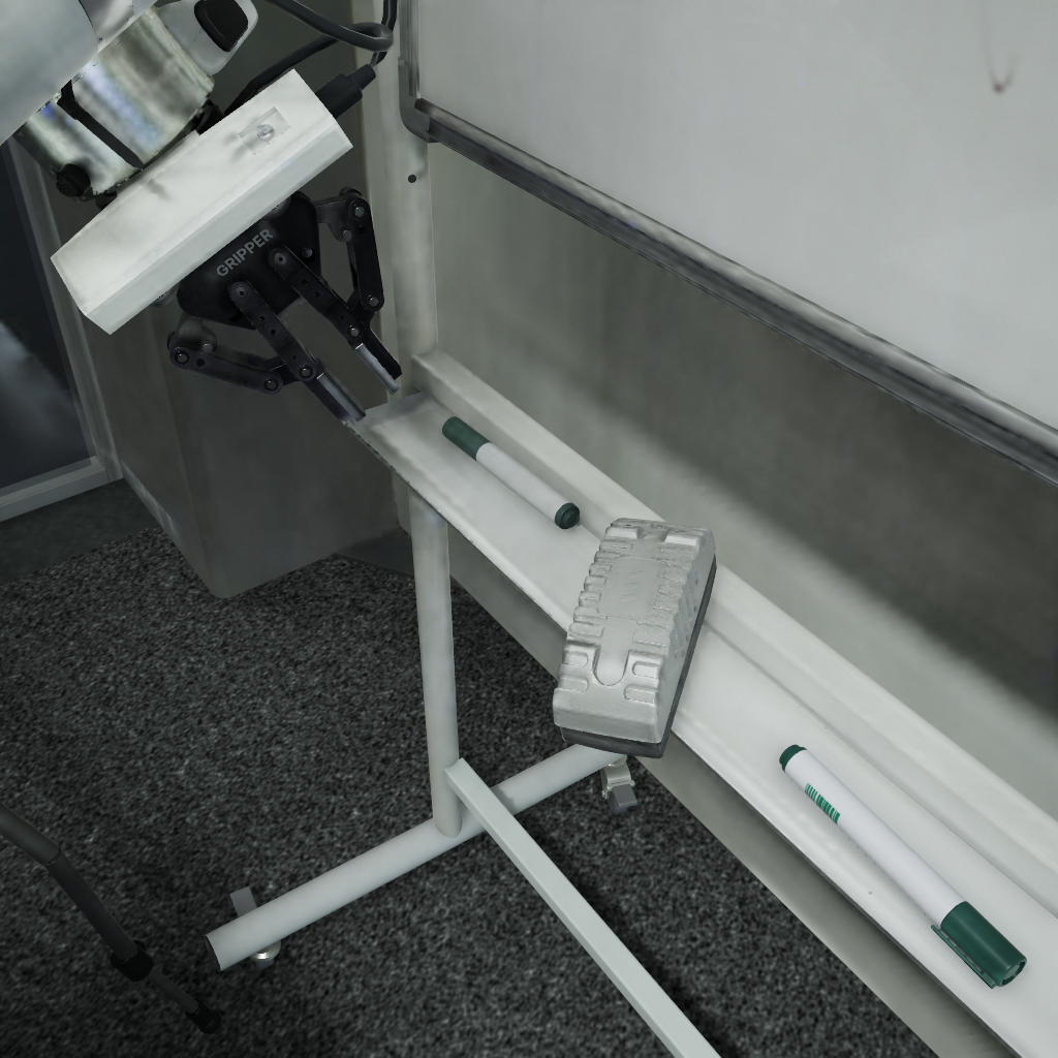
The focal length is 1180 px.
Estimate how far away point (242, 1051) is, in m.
1.173
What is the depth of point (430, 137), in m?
0.721
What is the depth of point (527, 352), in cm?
132.6
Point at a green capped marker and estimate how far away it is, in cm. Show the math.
Location: (828, 785)
Edges: (786, 748), (949, 911)
Apparent size = √((949 − 786)² + (911 − 748)²) = 231 px
Physical size ≈ 10.8 cm
Distance = focal length × physical size ÷ apparent size = 1180 × 10.8 ÷ 231 = 55.2 cm
